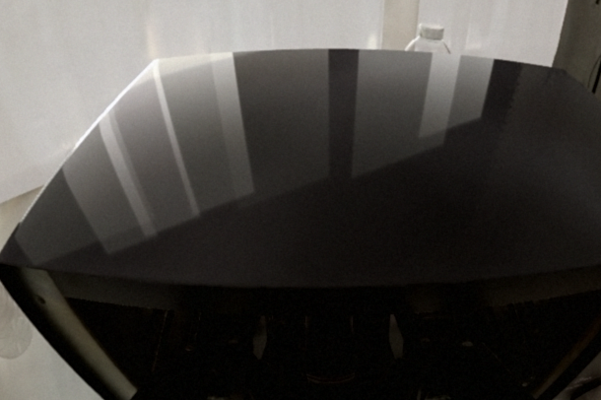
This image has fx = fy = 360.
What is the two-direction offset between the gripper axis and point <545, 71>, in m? 0.176 meters right, 0.163 meters up.
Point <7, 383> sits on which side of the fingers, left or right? Left.
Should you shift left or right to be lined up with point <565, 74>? Right.
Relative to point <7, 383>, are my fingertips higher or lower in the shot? Higher.
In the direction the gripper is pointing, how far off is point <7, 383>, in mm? Approx. 12 millimeters.
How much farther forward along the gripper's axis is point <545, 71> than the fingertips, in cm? Approx. 6.1 centimeters.
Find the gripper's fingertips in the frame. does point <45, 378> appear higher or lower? Lower.
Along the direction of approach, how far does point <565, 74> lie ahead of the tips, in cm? Approx. 6.2 centimeters.
